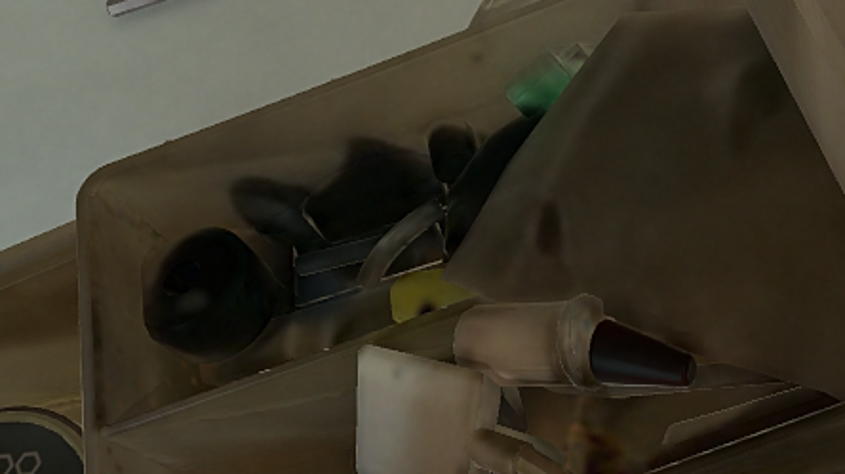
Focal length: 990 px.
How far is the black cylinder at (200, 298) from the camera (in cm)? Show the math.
Real span ≈ 2.4 cm
Edge pixels: (157, 342), (251, 248)
Apparent span = √((251 - 157)² + (342 - 248)²) = 133 px
Distance from the camera = focal length × real span / apparent span = 990 × 2.4 / 133 = 17.9 cm
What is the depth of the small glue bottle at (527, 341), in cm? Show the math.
Real span ≈ 3.1 cm
Edge pixels: (455, 341), (661, 341)
Apparent span = 661 - 455 = 206 px
Distance from the camera = focal length × real span / apparent span = 990 × 3.1 / 206 = 14.9 cm
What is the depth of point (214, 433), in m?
0.169
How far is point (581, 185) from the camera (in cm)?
15.3
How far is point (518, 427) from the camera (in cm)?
17.5
